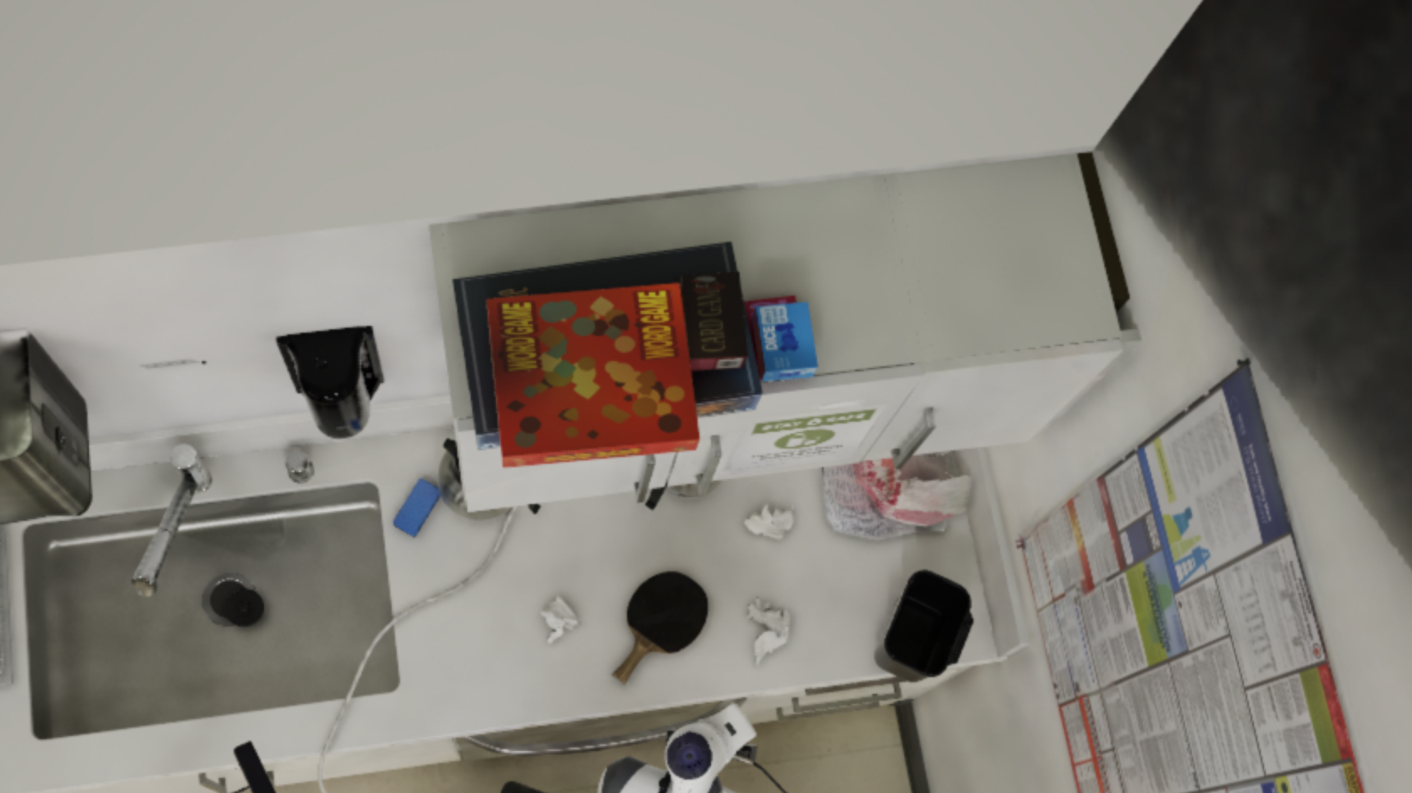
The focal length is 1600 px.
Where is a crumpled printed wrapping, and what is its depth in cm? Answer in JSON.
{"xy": [849, 509], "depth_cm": 320.6}
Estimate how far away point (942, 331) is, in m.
2.367
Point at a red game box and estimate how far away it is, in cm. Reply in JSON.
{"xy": [589, 378], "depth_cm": 218.5}
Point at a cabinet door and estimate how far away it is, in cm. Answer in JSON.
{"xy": [1014, 393], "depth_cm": 251.7}
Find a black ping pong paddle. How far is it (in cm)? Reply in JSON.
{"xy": [678, 598], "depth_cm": 317.6}
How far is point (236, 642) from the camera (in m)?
3.261
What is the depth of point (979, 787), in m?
3.478
